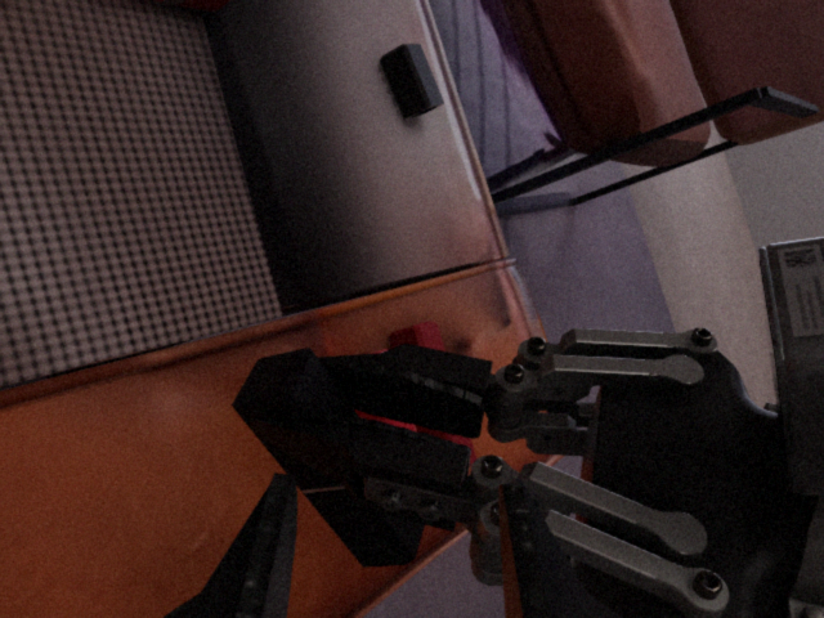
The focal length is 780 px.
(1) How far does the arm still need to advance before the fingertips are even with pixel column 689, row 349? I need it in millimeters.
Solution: 80
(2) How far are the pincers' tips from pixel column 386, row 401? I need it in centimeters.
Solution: 9.1
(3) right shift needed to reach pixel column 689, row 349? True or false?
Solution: True.
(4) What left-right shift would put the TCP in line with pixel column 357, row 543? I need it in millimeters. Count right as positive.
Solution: -14
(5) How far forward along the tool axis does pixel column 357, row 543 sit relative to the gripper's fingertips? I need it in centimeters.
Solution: 6.8
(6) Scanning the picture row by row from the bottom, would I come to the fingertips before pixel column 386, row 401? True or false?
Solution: True.
